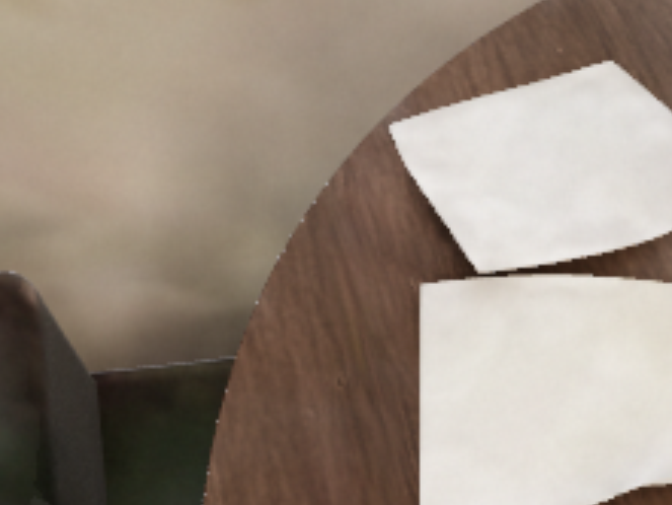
Quick one: depth of the white paper at (627,354)?
A: 18.3 in
B: 34.5 in
C: 65.1 in
Answer: A
How far apart, point to point, are point (305,254) and the white paper at (627,354)?
A: 3.8 in
B: 6.1 in
Answer: B
which one closer to camera, point (16,311) or point (418,327)?
A: point (16,311)
B: point (418,327)
Answer: B
please estimate depth for point (278,104)
A: 430.0 in
B: 206.9 in
C: 47.9 in
D: 99.6 in
Answer: C
How far does the camera sit from point (226,86)?
A: 10.2 in
B: 47.1 in
C: 21.9 in
Answer: B
How far apart are point (16,311) and point (217,254) in real space, point to point?
A: 17.1 in
B: 3.5 in
C: 7.8 in
D: 37.4 in
Answer: A
Which is at less depth: point (28,339) or point (217,254)?
A: point (28,339)
B: point (217,254)
Answer: A
Please report the distance between the lens and point (305,254).
A: 40.9 in
B: 20.8 in
C: 5.4 in
D: 10.6 in
Answer: B
